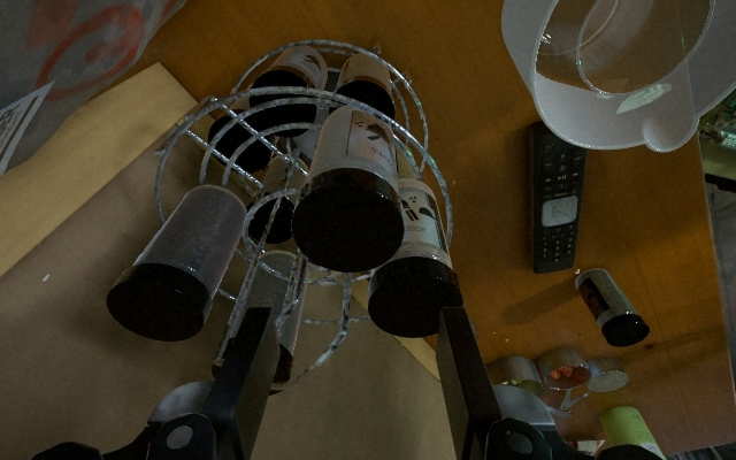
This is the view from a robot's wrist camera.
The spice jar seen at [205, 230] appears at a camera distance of 20.2 cm.
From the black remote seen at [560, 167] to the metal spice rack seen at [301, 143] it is 25.3 cm.
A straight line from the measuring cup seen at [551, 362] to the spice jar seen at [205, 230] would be 56.5 cm long.
